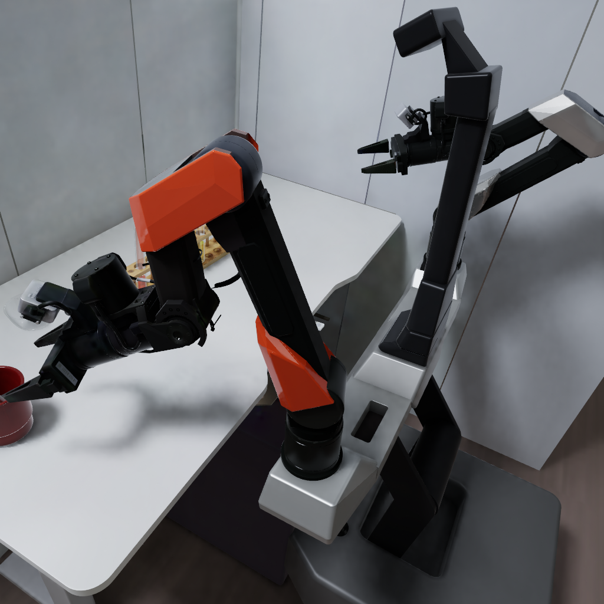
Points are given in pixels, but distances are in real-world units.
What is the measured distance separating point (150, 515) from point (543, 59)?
118.9 cm

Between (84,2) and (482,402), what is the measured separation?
1.544 metres

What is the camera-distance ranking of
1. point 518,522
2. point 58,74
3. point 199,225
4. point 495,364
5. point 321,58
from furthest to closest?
point 495,364 → point 321,58 → point 518,522 → point 58,74 → point 199,225

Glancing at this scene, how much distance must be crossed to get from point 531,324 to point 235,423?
1.013 m

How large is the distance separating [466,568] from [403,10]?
1.311 metres

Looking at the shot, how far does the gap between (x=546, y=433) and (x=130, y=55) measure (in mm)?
1612

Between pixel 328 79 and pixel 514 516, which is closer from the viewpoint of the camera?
pixel 514 516

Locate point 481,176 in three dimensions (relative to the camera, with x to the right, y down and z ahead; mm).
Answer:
(386, -269, 1037)

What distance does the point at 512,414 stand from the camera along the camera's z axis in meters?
1.599

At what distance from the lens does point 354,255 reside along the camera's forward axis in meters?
1.217

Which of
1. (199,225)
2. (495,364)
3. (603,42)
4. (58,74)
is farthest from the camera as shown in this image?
(495,364)

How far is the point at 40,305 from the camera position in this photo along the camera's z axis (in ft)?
1.778

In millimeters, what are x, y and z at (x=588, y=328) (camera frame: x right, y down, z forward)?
(792, 73, 1336)

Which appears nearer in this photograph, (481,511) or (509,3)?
(509,3)

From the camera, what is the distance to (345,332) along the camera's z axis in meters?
1.757

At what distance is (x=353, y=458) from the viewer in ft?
2.297

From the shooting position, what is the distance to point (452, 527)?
4.105 feet

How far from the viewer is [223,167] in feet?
1.438

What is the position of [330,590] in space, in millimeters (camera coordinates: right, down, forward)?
(60, 621, 1041)

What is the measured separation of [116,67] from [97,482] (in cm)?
86.0

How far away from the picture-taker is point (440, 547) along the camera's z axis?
1.209 metres

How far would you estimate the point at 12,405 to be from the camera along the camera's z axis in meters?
0.658

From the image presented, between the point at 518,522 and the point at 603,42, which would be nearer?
the point at 603,42
